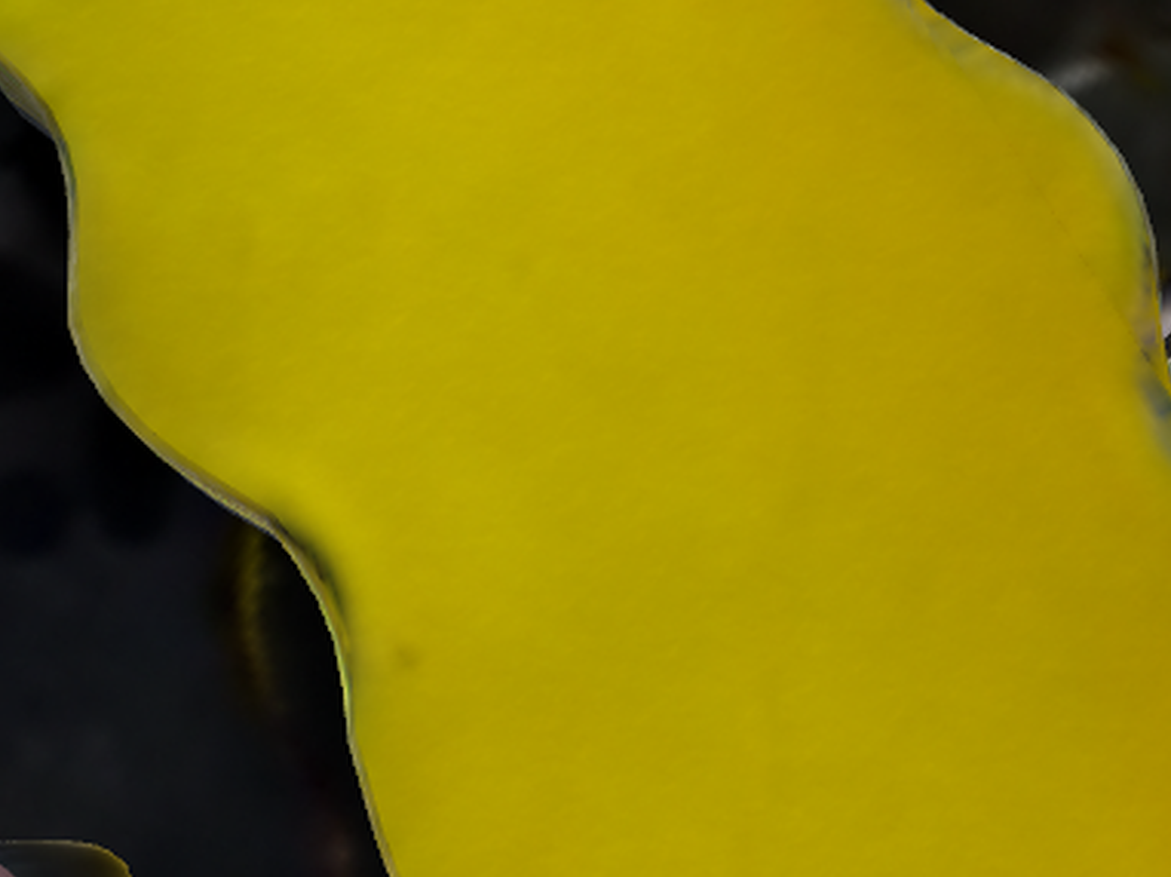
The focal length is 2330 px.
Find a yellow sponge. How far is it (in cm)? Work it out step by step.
Location: (829, 482)
Edge pixels: (331, 634), (1124, 162)
Size in pixels = √((1124 - 331)² + (634 - 162)²) = 923 px
Actual size ≈ 6.6 cm
Distance = focal length · actual size / size in pixels = 2330 · 6.6 / 923 = 16.7 cm
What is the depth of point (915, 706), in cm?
16.1
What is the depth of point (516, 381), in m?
0.165
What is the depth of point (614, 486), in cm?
16.4
